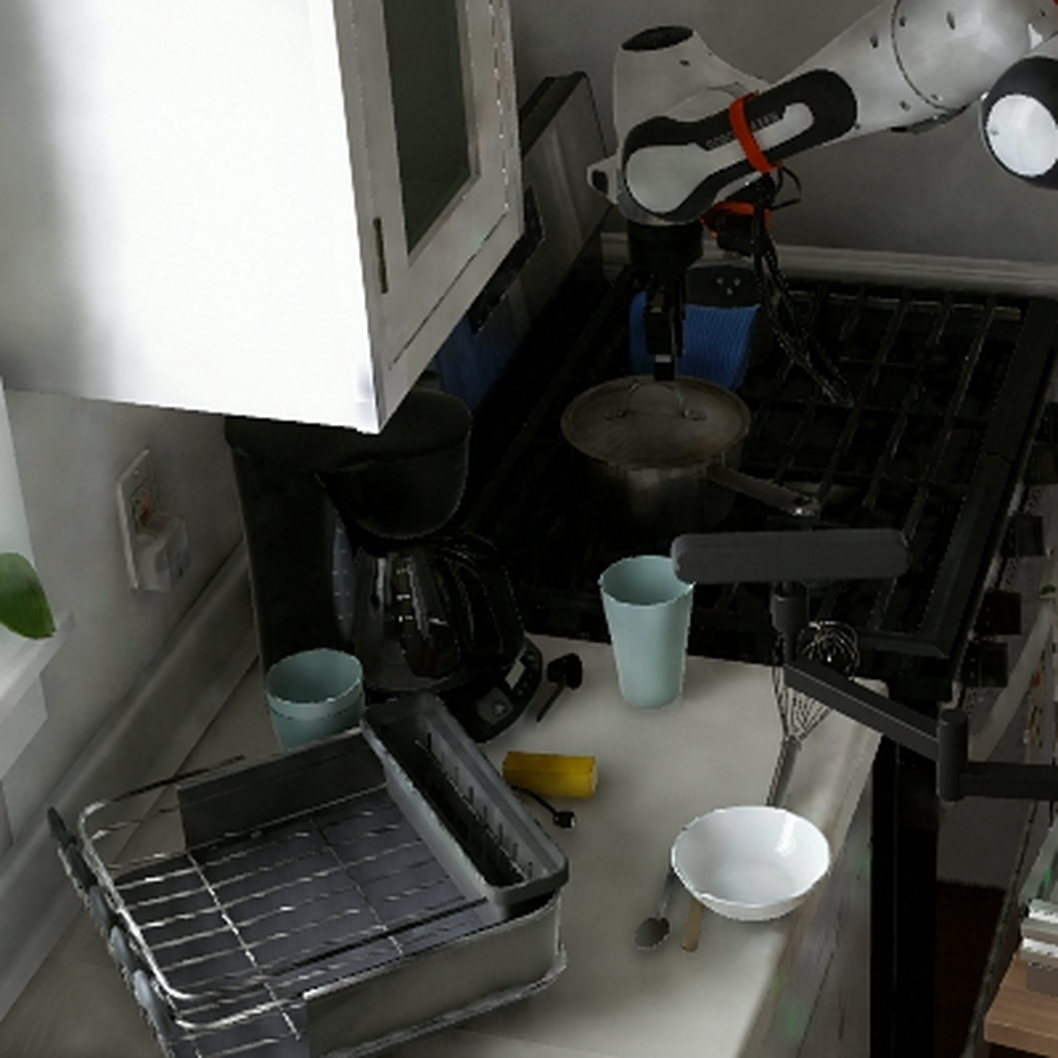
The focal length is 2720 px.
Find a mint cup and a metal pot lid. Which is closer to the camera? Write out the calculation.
Mint cup: at (331, 675), depth ≈ 246.7 cm
Metal pot lid: at (675, 429), depth ≈ 276.5 cm
Compare the depths: 246.7 < 276.5
Answer: mint cup
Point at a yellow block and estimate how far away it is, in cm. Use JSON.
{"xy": [554, 778], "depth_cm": 247.7}
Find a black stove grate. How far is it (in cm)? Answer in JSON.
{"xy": [940, 625], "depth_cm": 262.4}
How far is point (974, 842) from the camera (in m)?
3.007
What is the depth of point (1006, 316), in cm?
332.5
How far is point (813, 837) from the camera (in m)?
2.356
